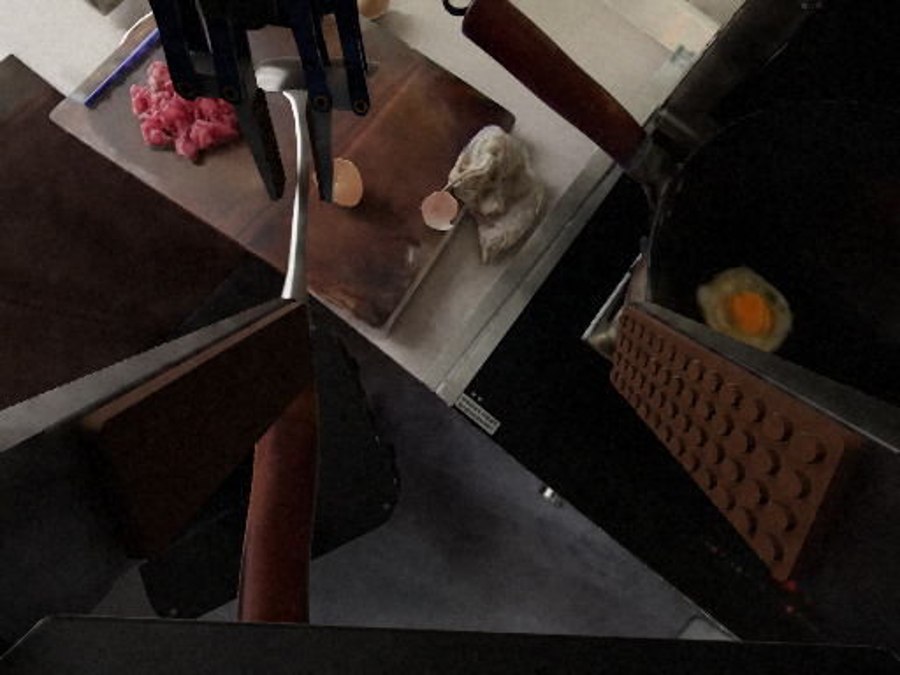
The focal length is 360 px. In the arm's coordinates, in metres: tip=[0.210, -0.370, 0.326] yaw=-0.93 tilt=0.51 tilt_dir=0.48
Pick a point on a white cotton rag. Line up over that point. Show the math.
White cotton rag: pixel (493, 169)
Spot straight below the gripper: (435, 378)
Gap right in the image ≈ 0.058 m
Gap up in the image ≈ 0.235 m
Image right, in the arm's axes = (cos(yaw), sin(yaw)) = (cos(-0.93), sin(-0.93)) = (0.598, -0.802)
Image up, in the arm's axes = (-sin(yaw), cos(yaw)) = (0.802, 0.598)
Move = gap right · image right + gap up · image up = 0.058 · (0.598, -0.802) + 0.235 · (0.802, 0.598) = (0.223, 0.094) m
Target = tip + move = (0.210, -0.370) + (0.223, 0.094) = (0.433, -0.276) m
Distance to move = √(0.223² + 0.094²) = 0.242 m
Lined up to begin with (within 0.02 m)? 0.242 ≥ 0.02, so no
